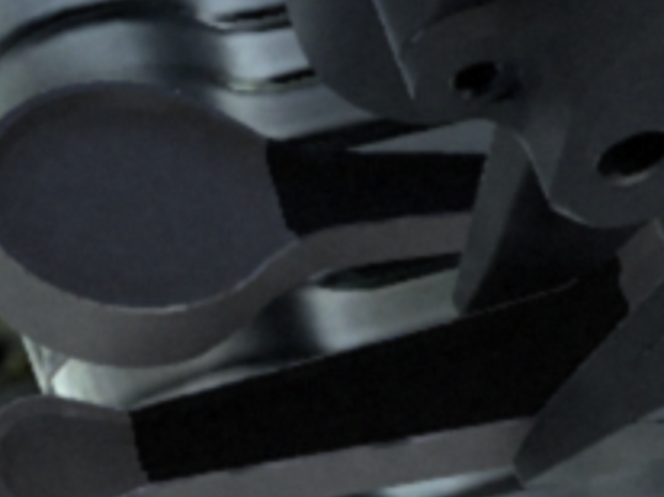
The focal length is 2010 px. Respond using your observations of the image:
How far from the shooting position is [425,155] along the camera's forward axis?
0.38m

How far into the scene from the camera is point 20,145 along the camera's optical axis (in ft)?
1.20

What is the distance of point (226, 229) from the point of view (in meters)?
0.36

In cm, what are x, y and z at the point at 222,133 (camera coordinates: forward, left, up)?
(37.7, 2.0, 2.1)

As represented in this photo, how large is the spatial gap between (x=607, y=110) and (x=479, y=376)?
0.13 meters

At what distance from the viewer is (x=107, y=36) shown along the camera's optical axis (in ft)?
1.34

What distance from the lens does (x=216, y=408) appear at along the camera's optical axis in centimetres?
25.6

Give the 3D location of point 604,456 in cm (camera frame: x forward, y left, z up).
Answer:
(25.0, -3.4, -2.6)

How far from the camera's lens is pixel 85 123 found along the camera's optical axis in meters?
0.37

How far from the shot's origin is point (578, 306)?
27.0cm

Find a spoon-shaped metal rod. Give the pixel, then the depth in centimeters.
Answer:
[56,254], 35.2 centimeters

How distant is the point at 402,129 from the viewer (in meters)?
0.43
